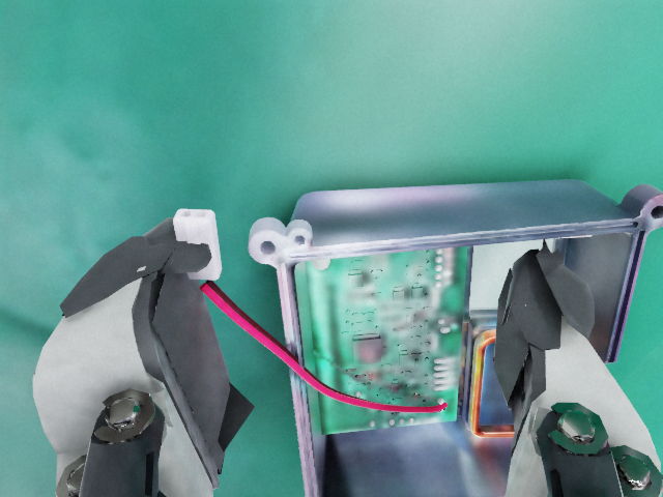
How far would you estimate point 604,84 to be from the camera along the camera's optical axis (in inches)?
5.07

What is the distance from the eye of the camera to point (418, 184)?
14.2 centimetres

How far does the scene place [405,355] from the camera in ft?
0.476

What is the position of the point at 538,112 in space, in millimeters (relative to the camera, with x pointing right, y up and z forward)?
(53, 35, 132)

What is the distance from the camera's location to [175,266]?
3.65 inches

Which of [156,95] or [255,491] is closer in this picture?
[156,95]

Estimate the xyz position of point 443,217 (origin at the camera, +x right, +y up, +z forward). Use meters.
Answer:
(0.025, 0.007, 0.117)

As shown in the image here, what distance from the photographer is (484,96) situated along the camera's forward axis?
0.131 meters

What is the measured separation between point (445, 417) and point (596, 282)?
0.061 m

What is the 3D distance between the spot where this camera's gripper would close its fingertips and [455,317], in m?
0.032

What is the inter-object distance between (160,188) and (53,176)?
0.030m

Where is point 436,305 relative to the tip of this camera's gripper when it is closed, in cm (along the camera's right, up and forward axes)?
(2.2, -1.0, 0.9)

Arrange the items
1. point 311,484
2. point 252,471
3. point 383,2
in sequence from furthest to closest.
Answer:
1. point 252,471
2. point 311,484
3. point 383,2

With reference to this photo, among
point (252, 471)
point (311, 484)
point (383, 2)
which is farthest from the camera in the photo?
point (252, 471)

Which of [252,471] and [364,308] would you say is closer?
[364,308]

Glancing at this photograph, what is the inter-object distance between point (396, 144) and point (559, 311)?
0.195 ft

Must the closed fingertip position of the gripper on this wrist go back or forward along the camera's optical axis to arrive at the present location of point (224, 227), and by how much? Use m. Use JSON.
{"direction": "forward", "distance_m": 0.020}

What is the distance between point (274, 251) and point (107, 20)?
73 mm

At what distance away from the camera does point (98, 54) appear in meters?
0.129

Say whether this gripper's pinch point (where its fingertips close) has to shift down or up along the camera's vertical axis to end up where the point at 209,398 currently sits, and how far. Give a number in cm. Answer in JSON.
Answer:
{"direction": "down", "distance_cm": 2.7}

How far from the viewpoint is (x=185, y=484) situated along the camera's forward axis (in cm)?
8.8

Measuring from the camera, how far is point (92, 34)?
0.417 ft

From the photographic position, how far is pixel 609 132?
5.28 inches

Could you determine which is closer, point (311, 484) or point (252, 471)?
point (311, 484)

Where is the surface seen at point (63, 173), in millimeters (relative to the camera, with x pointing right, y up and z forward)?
(-75, 21, 144)

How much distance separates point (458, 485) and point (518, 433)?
0.218 ft
